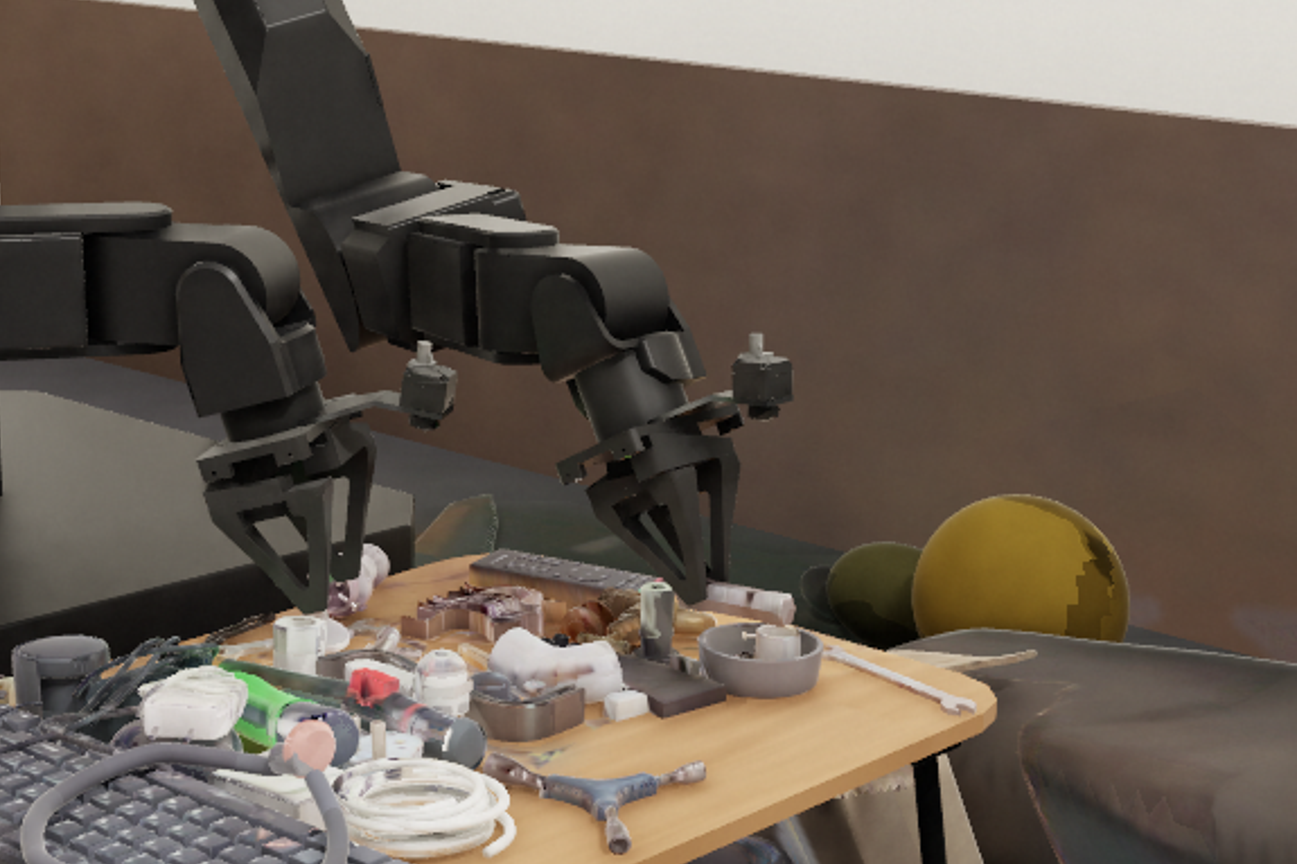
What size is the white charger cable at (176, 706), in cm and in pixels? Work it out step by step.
True size ~ 5.8 cm
Edge pixels: (135, 713), (247, 696)
Apparent size = sqrt((247 - 135)**2 + (713 - 696)**2) = 113 px
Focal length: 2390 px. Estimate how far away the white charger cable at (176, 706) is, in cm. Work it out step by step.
Distance from the camera = focal length * true size / apparent size = 2390 * 5.8 / 113 = 122.7 cm
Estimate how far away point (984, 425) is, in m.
2.450
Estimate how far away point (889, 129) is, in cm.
245.0
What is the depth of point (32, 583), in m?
1.586
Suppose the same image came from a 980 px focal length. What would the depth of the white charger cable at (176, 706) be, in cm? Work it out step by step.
Distance from the camera = focal length * true size / apparent size = 980 * 5.8 / 113 = 50.3 cm
